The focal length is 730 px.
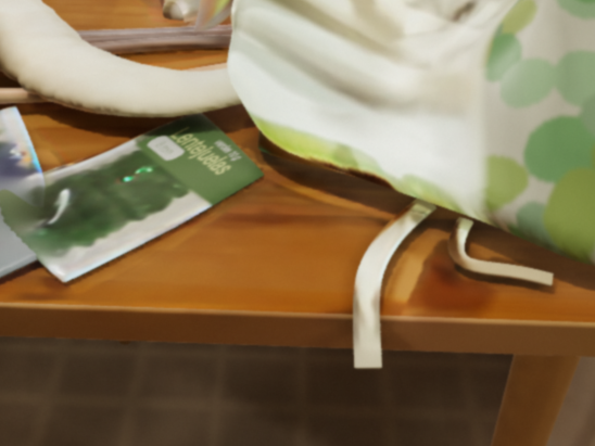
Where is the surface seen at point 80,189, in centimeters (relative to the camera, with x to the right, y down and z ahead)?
(-11.9, -1.9, 39.3)

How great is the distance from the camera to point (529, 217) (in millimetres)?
350

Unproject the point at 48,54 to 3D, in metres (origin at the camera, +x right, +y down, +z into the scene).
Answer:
(-0.160, -0.108, 0.458)

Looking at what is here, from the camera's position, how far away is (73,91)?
1.420 feet

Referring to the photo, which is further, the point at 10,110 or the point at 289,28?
the point at 10,110

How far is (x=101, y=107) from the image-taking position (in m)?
0.429

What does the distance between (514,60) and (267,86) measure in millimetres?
126

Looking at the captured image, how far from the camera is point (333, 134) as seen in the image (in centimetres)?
38.5

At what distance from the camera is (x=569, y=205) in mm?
348

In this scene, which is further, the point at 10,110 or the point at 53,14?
the point at 53,14

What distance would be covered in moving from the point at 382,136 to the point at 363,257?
68 mm

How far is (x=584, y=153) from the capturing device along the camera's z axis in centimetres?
35.3

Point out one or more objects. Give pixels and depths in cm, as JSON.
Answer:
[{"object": "green packet", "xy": [163, 167], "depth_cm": 41.2}, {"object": "flat packet", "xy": [5, 144], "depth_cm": 41.9}]

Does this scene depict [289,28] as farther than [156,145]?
No

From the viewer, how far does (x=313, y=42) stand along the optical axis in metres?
0.395

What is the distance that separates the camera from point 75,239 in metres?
0.362

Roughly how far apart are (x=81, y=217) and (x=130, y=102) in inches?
3.47

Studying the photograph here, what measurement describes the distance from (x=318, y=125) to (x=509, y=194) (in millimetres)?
104
